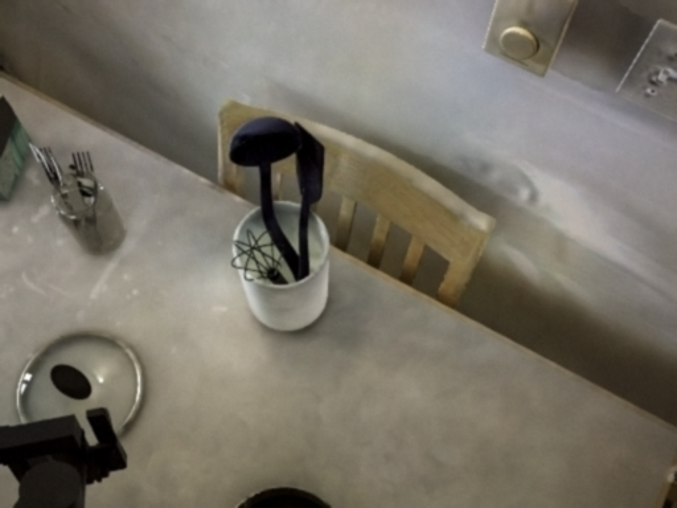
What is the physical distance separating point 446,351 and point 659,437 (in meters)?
0.31

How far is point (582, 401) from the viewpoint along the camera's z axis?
43.70 inches

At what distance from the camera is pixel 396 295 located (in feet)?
3.84

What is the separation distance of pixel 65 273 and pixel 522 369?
2.240ft

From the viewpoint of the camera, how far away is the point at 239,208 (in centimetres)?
122.5

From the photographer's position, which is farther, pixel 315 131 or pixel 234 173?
pixel 234 173

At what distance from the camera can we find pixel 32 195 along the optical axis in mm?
1230

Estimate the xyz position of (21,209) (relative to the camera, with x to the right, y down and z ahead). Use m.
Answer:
(-0.486, -0.068, 1.220)

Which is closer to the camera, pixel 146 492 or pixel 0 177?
pixel 146 492

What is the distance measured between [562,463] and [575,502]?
0.168ft

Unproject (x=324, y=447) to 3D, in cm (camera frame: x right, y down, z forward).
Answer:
(-1.9, 26.4, 108.0)

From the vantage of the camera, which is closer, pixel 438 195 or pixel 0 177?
pixel 438 195

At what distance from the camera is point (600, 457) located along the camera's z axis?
108.0cm

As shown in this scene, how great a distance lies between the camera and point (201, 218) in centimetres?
121.7

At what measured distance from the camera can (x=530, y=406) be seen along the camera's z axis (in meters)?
1.11

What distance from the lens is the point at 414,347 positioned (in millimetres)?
1139

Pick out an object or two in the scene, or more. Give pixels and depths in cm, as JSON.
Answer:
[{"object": "silver fork", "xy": [58, 175], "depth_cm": 107.3}, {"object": "black ladle", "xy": [245, 148], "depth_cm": 97.2}, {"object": "black whisk", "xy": [274, 279], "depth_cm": 104.8}, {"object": "black spatula", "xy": [303, 158], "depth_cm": 97.8}, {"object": "clear glass cutlery jar", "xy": [101, 218], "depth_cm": 110.1}]

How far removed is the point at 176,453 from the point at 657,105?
0.74 m
